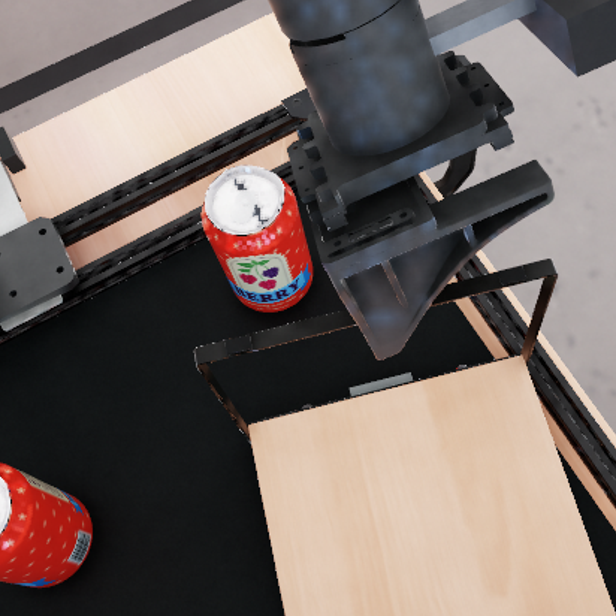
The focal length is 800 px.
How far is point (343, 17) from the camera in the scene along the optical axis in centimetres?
30.4

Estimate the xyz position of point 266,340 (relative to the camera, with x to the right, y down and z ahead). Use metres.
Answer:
(-0.022, 0.017, 0.432)

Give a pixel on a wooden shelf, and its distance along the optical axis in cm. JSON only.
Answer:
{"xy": [471, 540], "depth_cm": 50.8}

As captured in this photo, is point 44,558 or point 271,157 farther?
point 271,157

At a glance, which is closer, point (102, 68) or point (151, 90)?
point (151, 90)

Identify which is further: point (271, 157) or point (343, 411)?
point (271, 157)

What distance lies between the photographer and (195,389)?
0.617 meters

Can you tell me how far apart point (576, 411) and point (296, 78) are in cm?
38.4

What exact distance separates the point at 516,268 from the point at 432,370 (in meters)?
0.184

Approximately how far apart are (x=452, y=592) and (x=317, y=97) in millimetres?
321

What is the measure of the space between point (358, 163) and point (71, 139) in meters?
0.460

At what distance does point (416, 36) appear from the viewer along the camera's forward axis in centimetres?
32.1

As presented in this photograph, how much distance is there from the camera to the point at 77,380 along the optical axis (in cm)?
63.1

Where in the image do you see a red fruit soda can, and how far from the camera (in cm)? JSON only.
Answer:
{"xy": [257, 216], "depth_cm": 53.2}

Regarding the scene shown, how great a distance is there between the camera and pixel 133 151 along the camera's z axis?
28.24 inches

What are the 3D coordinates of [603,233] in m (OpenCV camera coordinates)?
(0.575, -0.144, 1.543)

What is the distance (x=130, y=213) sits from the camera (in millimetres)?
687

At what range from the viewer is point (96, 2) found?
194.0 centimetres

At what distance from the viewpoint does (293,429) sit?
0.550 meters
